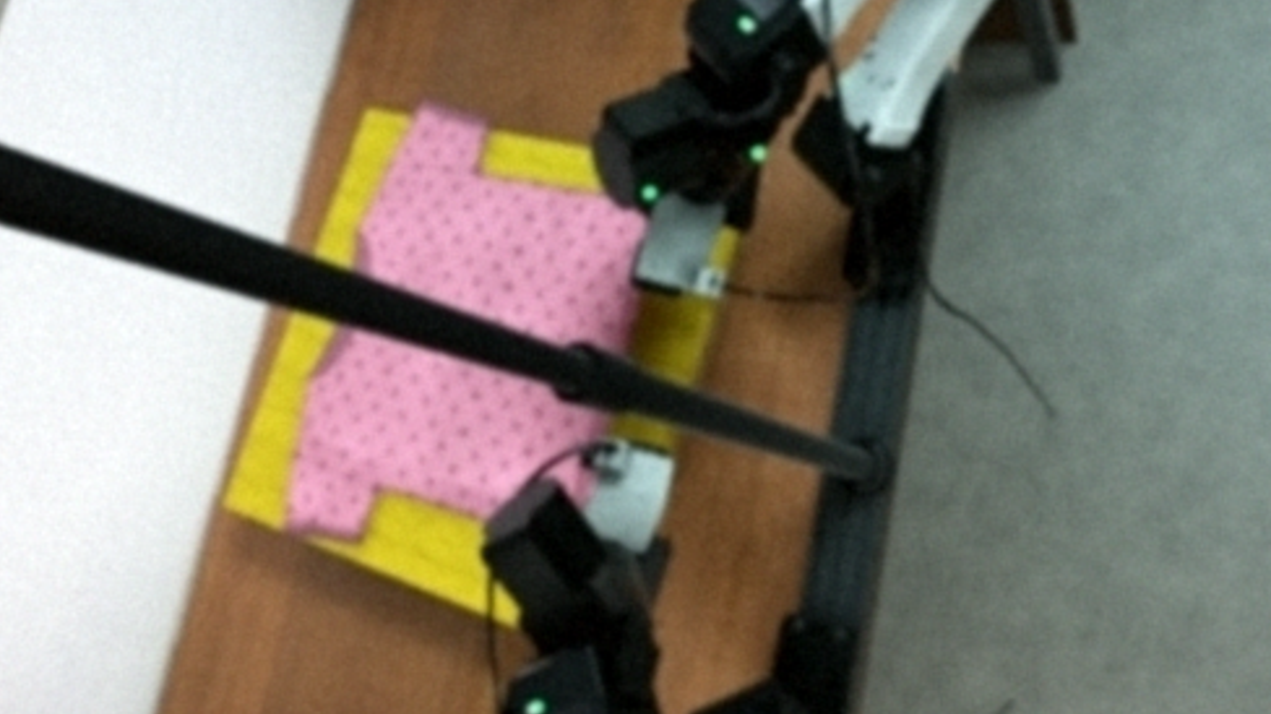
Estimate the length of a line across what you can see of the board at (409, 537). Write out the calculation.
True span ≈ 7.3 cm
Edges: (394, 575), (424, 503)
Span in pixels = sqrt((424 - 394)^2 + (575 - 503)^2) = 78 px
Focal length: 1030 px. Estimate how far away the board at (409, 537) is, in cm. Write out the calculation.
Distance from the camera = focal length * true span / span in pixels = 1030 * 7.3 / 78 = 96.4 cm
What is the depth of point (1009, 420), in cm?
163.9
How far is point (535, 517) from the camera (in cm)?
62.3
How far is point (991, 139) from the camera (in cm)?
175.9
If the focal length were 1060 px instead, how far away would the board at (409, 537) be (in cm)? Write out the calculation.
Distance from the camera = focal length * true span / span in pixels = 1060 * 7.3 / 78 = 99.2 cm
